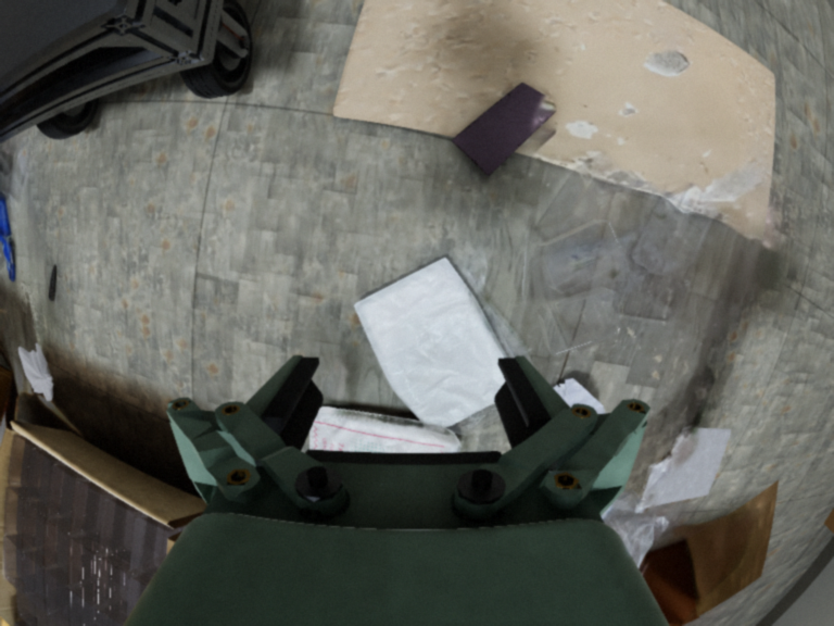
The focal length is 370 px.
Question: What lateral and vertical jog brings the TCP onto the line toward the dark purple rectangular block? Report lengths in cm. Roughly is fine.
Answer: right: 12, up: 19

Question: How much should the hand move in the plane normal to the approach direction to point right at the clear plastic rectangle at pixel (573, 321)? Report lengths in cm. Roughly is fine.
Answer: right: 23, down: 8

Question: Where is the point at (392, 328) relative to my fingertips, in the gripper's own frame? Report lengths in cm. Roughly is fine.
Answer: left: 3, down: 10, forward: 34

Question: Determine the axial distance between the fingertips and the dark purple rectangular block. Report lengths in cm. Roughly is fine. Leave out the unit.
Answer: 35

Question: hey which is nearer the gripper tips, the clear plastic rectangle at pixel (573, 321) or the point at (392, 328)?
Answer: point at (392, 328)

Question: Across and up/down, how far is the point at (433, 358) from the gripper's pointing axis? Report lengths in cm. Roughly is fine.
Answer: right: 3, down: 14

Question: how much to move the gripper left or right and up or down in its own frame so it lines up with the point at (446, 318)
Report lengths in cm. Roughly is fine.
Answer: right: 5, down: 8

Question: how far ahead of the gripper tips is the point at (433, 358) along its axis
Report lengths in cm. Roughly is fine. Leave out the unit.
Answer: 35

